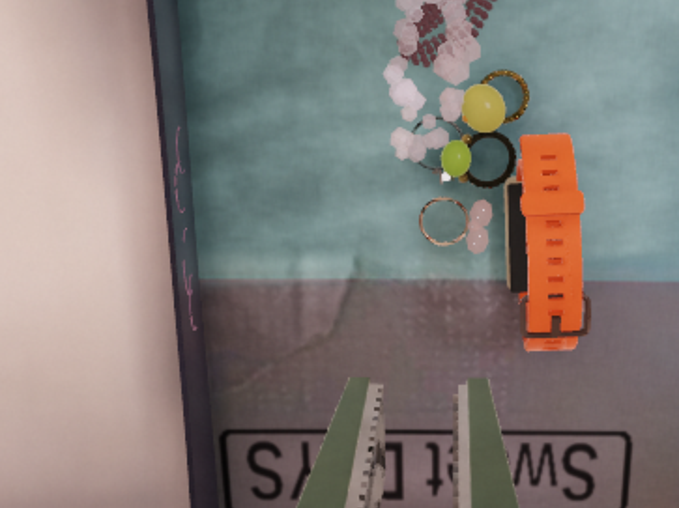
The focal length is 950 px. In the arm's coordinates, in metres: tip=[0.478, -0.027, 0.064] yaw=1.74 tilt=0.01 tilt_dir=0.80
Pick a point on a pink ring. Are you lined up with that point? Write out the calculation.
Pink ring: at (474, 245)
Where the gripper would land: (431, 231)
Error right in the image ≈ 0.016 m
Error up in the image ≈ -0.003 m
Image right, in the arm's axes = (cos(yaw), sin(yaw)) = (cos(1.74), sin(1.74)) = (-0.168, 0.986)
Image up, in the arm's axes = (-sin(yaw), cos(yaw)) = (-0.986, -0.168)
Move = error right × image right + error up × image up = 0.016 × (-0.168, 0.986) + (-0.003) × (-0.986, -0.168) = (0.000, 0.016) m
Goal = tip + move = (0.478, -0.027) + (0.000, 0.016) = (0.478, -0.011) m
Distance to move = √(0.000² + 0.016²) = 0.016 m
Lined up (within 0.02 m)? 0.016 < 0.02, so yes
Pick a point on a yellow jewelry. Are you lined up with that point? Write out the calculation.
Yellow jewelry: at (489, 103)
Where the gripper would land: (431, 231)
Error right in the image ≈ 0.020 m
Error up in the image ≈ 0.049 m
Image right, in the arm's axes = (cos(yaw), sin(yaw)) = (cos(1.74), sin(1.74)) = (-0.168, 0.986)
Image up, in the arm's axes = (-sin(yaw), cos(yaw)) = (-0.986, -0.168)
Move = error right × image right + error up × image up = 0.020 × (-0.168, 0.986) + 0.049 × (-0.986, -0.168) = (-0.052, 0.011) m
Goal = tip + move = (0.478, -0.027) + (-0.052, 0.011) = (0.426, -0.016) m
Distance to move = √((-0.052)² + 0.011²) = 0.053 m
Lined up (within 0.02 m)? 0.053 ≥ 0.02, so no
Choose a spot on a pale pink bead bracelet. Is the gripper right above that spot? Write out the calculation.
Pale pink bead bracelet: at (446, 68)
Where the gripper would land: (431, 231)
Error right in the image ≈ 0.006 m
Error up in the image ≈ 0.062 m
Image right, in the arm's axes = (cos(yaw), sin(yaw)) = (cos(1.74), sin(1.74)) = (-0.168, 0.986)
Image up, in the arm's axes = (-sin(yaw), cos(yaw)) = (-0.986, -0.168)
Move = error right × image right + error up × image up = 0.006 × (-0.168, 0.986) + 0.062 × (-0.986, -0.168) = (-0.062, -0.004) m
Goal = tip + move = (0.478, -0.027) + (-0.062, -0.004) = (0.416, -0.031) m
Distance to move = √((-0.062)² + (-0.004)²) = 0.062 m
Lined up (within 0.02 m)? 0.062 ≥ 0.02, so no
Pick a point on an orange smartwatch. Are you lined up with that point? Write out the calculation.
Orange smartwatch: at (543, 303)
Where the gripper would land: (431, 231)
Error right in the image ≈ 0.036 m
Error up in the image ≈ -0.004 m
Image right, in the arm's axes = (cos(yaw), sin(yaw)) = (cos(1.74), sin(1.74)) = (-0.168, 0.986)
Image up, in the arm's axes = (-sin(yaw), cos(yaw)) = (-0.986, -0.168)
Move = error right × image right + error up × image up = 0.036 × (-0.168, 0.986) + (-0.004) × (-0.986, -0.168) = (-0.002, 0.036) m
Goal = tip + move = (0.478, -0.027) + (-0.002, 0.036) = (0.476, 0.009) m
Distance to move = √((-0.002)² + 0.036²) = 0.036 m
Lined up (within 0.02 m)? 0.036 ≥ 0.02, so no
